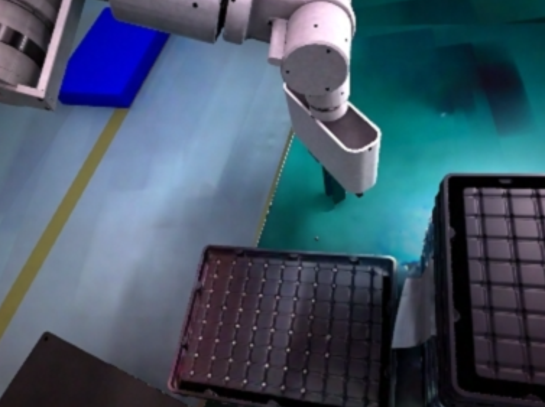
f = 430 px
Which one is closer to the lens, the black tray at (353, 390) or the spot at pixel (373, 93), in this image?
Answer: The black tray at (353, 390)
I'm trying to tell which is farther from the camera, the spot at pixel (80, 65) or the spot at pixel (109, 290).
Answer: The spot at pixel (80, 65)
how far away is the spot at pixel (54, 322) from the camera in this shot
Use feet.
Answer: Approximately 4.8 ft
